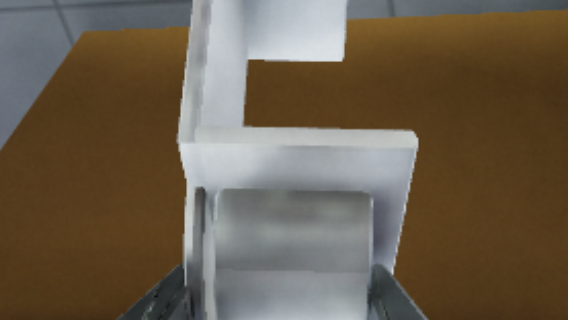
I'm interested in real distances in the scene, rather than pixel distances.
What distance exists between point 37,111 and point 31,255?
1.209 feet

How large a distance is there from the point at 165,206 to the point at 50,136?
312 millimetres

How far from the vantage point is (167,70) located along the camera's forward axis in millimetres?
1678

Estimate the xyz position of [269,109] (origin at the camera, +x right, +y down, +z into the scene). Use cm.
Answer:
(-2.3, -8.0, 152.5)

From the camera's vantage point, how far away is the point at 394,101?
4.832 ft

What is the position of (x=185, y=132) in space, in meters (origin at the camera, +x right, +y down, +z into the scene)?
(-0.013, -0.004, 0.123)

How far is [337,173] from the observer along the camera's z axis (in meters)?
0.128

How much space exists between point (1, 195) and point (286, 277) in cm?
143.5

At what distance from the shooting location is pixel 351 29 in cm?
165.6

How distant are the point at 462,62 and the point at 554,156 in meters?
0.275

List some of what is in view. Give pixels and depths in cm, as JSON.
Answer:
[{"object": "light grey clip", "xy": [275, 261], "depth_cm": 13.1}]

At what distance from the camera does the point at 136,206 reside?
4.622 ft

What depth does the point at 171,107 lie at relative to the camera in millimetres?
1587

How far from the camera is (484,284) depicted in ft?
3.789

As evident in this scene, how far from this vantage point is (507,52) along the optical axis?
1.510m
